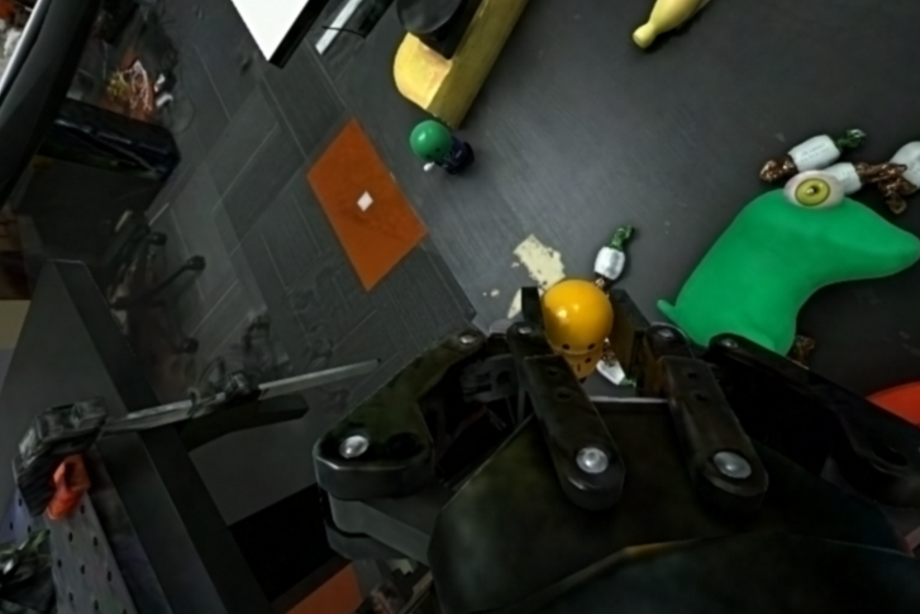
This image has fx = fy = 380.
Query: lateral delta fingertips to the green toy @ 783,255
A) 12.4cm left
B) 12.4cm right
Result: B) 12.4cm right
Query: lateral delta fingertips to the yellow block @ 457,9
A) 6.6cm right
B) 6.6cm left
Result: B) 6.6cm left
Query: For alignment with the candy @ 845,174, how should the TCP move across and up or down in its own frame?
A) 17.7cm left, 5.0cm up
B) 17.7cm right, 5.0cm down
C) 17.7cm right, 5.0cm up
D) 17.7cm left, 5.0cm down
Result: C) 17.7cm right, 5.0cm up
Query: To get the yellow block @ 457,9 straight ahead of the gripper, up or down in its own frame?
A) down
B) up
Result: B) up
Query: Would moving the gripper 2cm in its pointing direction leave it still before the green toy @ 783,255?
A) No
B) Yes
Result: B) Yes
